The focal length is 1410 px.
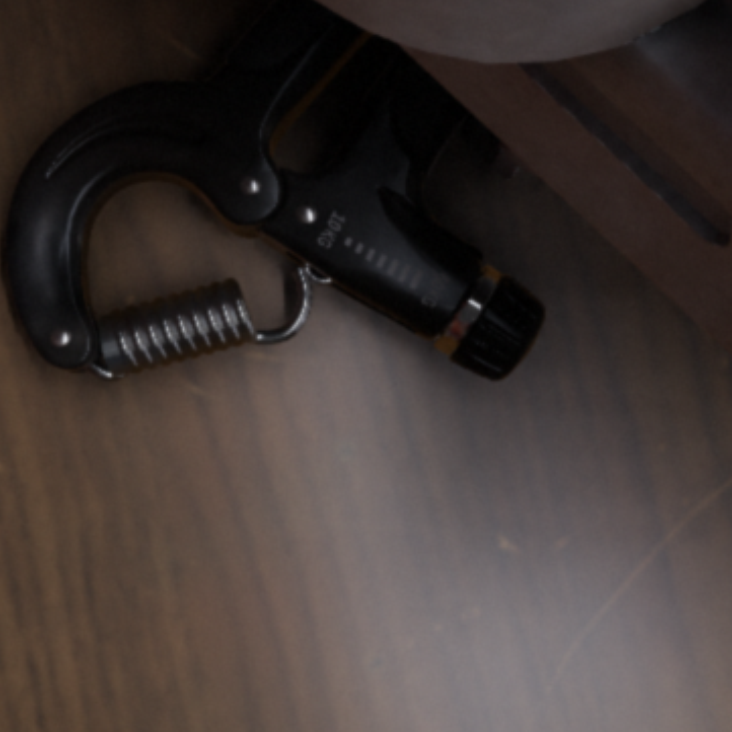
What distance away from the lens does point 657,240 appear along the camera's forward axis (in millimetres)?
237

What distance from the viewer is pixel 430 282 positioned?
11.28 inches

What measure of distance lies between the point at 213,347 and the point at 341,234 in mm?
35

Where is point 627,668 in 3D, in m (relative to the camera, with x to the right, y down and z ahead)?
(0.056, 0.065, 0.304)

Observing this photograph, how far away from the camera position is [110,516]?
11.76 inches

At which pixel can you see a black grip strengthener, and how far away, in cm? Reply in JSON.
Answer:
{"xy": [242, 112], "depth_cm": 28.7}

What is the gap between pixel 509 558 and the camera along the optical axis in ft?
0.997

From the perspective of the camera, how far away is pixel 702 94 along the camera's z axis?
18.9 centimetres

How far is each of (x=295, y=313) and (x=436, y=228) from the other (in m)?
0.034

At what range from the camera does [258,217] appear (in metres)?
0.287

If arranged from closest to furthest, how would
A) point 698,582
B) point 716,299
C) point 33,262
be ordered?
1. point 716,299
2. point 33,262
3. point 698,582

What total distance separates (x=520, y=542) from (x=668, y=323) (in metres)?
0.059

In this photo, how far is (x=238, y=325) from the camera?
288 mm

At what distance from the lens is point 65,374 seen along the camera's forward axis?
0.301m

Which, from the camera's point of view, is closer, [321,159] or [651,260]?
[651,260]

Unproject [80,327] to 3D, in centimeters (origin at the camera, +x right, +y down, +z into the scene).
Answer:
(-5.8, -0.8, 28.5)
